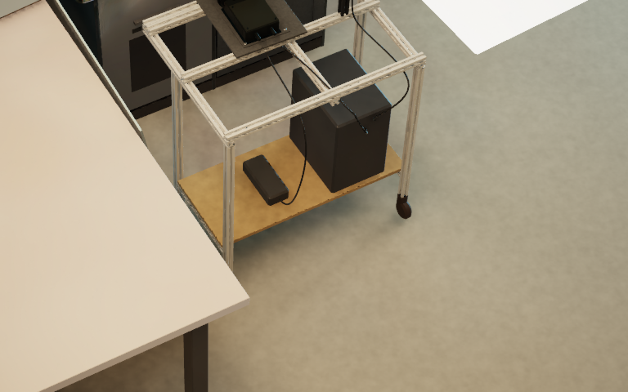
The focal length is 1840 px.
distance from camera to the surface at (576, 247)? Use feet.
Close to 15.7 ft.

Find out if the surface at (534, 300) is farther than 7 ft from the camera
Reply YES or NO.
YES

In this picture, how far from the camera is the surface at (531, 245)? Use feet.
Estimated at 15.7 ft.

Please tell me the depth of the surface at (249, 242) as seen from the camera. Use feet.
15.6 ft, roughly.

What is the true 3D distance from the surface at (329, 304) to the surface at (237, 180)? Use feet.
1.3 ft or so.

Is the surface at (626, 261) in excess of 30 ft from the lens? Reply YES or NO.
NO

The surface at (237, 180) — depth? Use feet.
Maybe 15.3 ft.

